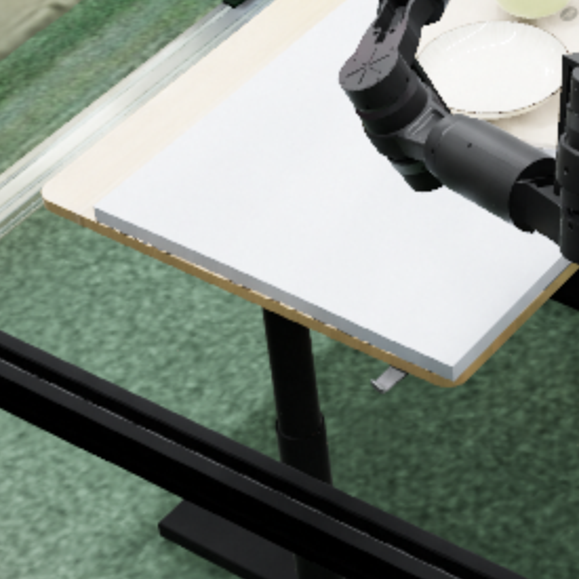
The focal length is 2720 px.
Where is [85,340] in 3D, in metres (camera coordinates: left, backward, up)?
(0.288, -3.872, -0.071)

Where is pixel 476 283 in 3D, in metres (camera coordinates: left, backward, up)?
(-0.202, -2.940, 0.007)

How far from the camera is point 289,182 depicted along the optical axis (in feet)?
10.19

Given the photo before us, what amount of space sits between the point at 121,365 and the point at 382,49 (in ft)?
4.29

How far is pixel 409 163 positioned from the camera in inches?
103.66

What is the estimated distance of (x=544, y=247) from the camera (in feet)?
9.76

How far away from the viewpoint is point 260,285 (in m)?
2.99

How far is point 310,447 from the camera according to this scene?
3229 millimetres

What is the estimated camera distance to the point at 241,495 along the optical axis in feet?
6.39

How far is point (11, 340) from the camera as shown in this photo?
82.58 inches

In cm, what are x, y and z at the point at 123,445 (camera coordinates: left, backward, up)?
(12.2, -201.2, -11.4)

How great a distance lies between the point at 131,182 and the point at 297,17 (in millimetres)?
384

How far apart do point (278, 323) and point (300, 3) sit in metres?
0.50

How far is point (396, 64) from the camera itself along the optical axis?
8.456 feet

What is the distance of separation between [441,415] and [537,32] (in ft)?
2.17

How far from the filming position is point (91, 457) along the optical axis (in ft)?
12.09
